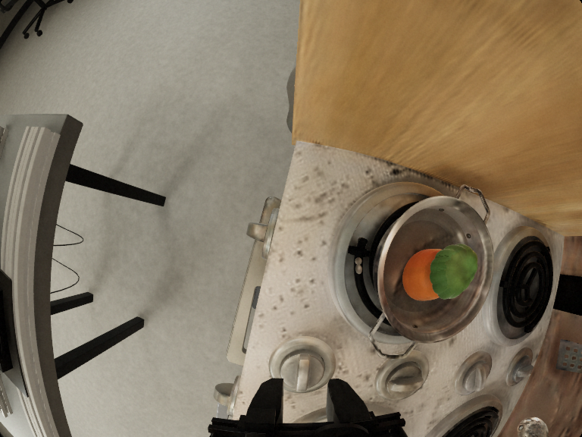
Of the two, pixel column 362, row 174 and the green orange toy @ column 458, row 273, which is closest to the camera? Reply in plain English. The closer one is the green orange toy @ column 458, row 273.
How far into the scene is the hob knob @ column 308, row 368, counting from the camera (metres)? Reply in plain English. That's 0.161 meters.
Please verify whether the lens is less than 0.5 meters from pixel column 138, row 313. no
depth of pixel column 154, row 166
Give it in metres. Reply in plain English. Depth: 0.799 meters.
How far is the green orange toy @ column 458, row 273 located from the hob knob @ column 308, row 368 (metres)? Reply in plain English. Approximately 0.123 meters.
